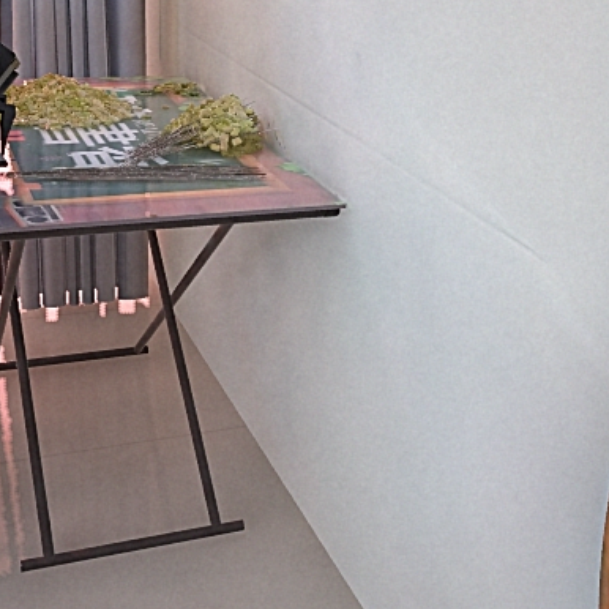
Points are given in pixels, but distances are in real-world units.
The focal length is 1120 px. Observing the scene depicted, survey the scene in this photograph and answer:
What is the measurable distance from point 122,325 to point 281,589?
4.328ft

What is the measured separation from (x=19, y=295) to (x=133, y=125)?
1.122m

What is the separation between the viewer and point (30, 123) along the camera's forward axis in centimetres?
243.5

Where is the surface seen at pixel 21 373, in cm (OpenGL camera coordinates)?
(-59.3, -14.2, -241.2)

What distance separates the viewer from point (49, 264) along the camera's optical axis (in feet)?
10.872

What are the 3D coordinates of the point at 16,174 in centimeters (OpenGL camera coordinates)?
(-52.7, 24.0, -208.1)

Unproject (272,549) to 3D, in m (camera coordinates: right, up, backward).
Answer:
(-0.063, -0.493, -2.300)

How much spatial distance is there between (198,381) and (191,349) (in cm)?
19.9

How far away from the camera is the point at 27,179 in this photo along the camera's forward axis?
2.063 meters

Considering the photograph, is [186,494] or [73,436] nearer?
[186,494]

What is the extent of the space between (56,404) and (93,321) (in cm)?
52.5

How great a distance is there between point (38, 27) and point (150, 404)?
107.6 centimetres

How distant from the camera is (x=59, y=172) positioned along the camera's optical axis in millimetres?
2082

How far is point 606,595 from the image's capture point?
1.294 metres

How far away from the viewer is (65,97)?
98.36 inches

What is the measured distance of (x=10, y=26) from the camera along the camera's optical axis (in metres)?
3.114

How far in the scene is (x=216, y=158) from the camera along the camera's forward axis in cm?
224.7

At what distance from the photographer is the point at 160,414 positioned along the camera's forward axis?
281.8 centimetres

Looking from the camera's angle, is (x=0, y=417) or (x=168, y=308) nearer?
(x=168, y=308)

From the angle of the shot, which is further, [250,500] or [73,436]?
[73,436]

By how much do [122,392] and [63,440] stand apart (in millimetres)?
273
